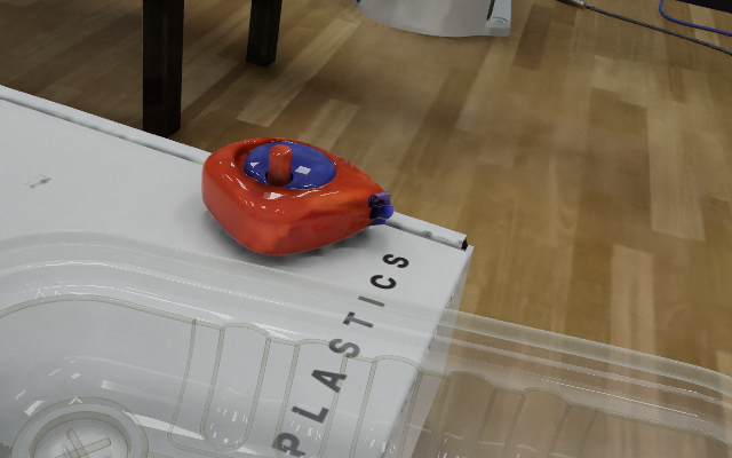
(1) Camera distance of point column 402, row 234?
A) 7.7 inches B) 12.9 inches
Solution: B) 12.9 inches
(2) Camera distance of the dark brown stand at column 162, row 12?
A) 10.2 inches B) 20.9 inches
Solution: B) 20.9 inches
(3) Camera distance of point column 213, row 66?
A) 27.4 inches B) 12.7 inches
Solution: A) 27.4 inches
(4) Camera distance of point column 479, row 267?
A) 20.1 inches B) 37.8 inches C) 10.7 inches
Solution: A) 20.1 inches
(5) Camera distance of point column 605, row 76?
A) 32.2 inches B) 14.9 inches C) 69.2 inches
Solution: A) 32.2 inches
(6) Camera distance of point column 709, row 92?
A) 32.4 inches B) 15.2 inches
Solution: A) 32.4 inches
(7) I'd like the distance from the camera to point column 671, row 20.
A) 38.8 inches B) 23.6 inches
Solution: A) 38.8 inches
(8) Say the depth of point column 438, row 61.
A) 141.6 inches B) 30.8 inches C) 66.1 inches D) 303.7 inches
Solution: B) 30.8 inches
